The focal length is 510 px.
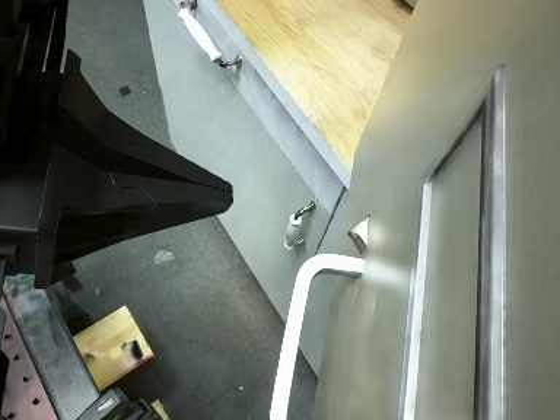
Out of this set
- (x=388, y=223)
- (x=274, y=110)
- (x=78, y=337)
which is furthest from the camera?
(x=78, y=337)

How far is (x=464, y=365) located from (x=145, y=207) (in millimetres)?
118

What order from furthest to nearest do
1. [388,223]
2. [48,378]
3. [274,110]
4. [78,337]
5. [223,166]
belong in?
[78,337] → [223,166] → [274,110] → [48,378] → [388,223]

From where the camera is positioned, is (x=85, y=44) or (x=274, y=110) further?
(x=85, y=44)

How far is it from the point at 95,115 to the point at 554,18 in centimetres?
14.2

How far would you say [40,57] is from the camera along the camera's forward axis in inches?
7.81

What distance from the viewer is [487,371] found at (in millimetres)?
92

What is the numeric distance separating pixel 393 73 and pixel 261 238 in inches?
30.67

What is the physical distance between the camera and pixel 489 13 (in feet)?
0.472

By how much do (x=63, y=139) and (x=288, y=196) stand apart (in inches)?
24.59

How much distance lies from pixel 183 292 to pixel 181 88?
572 mm

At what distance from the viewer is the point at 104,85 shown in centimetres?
162.9

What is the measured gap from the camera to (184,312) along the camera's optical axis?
1335mm

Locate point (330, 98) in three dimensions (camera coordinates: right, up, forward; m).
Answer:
(0.056, 0.125, 0.572)

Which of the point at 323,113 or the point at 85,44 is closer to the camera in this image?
the point at 323,113

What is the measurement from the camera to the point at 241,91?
0.752m

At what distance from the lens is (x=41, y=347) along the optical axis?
530mm

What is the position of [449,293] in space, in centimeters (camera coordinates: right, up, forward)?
(4.1, -2.0, 12.6)

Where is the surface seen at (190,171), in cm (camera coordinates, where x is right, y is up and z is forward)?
(-3.5, 1.5, 19.7)

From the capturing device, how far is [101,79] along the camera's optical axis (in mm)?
1638

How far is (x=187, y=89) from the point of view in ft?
3.311

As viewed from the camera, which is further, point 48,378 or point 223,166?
point 223,166

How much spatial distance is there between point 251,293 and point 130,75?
839 millimetres
